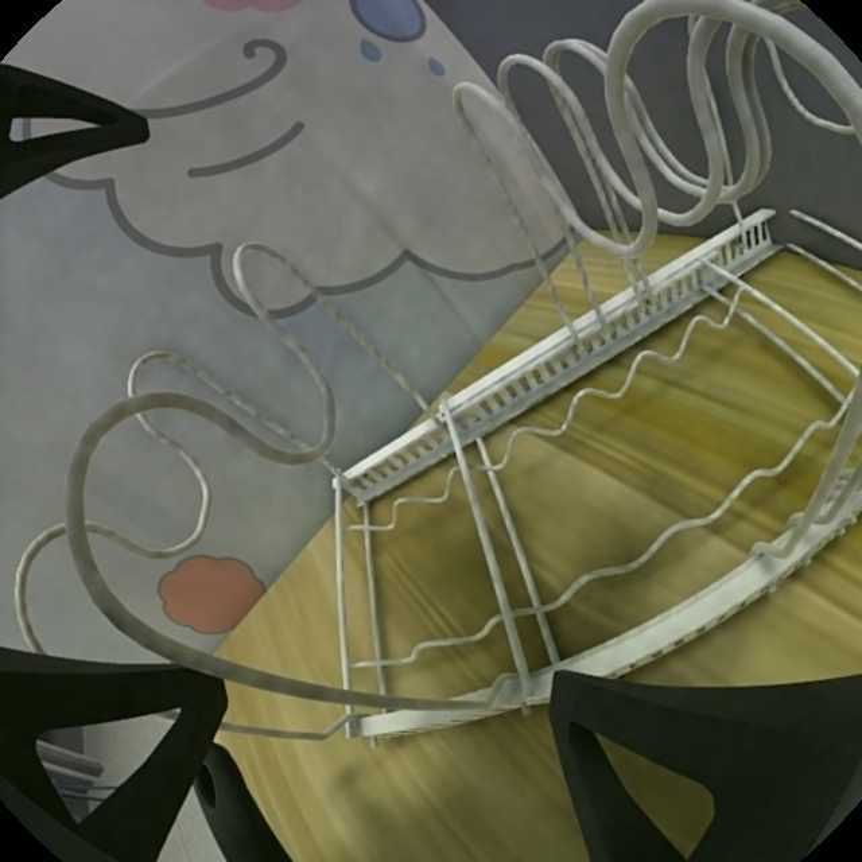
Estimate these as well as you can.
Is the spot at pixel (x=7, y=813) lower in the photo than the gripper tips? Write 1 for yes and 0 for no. 1
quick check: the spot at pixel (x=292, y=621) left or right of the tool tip left
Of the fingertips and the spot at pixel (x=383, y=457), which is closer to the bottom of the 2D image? the fingertips
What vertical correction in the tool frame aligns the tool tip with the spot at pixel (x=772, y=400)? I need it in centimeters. 8.8 up
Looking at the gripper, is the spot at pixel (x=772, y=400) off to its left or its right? right
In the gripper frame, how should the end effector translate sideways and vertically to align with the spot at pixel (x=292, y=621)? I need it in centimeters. 9.2 left, 6.3 down
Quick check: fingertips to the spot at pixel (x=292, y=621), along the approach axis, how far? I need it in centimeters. 18.7
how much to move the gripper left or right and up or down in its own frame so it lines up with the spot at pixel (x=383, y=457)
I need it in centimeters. 1.9 left, 6.3 up
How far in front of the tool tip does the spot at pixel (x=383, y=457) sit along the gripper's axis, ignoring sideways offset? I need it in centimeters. 17.6
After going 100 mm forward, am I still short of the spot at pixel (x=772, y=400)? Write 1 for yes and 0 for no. 0
